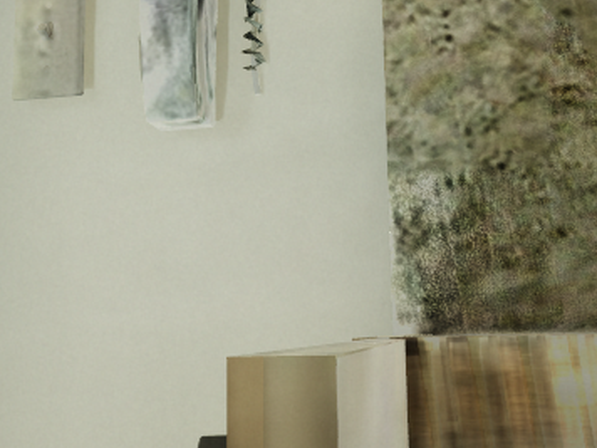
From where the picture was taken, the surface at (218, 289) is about 722 mm away.
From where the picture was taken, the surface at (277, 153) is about 725 mm away.
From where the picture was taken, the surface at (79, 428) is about 735 mm away.
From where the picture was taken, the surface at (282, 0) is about 741 mm away.
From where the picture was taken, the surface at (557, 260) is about 641 mm away.
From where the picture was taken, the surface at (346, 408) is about 146 mm away.
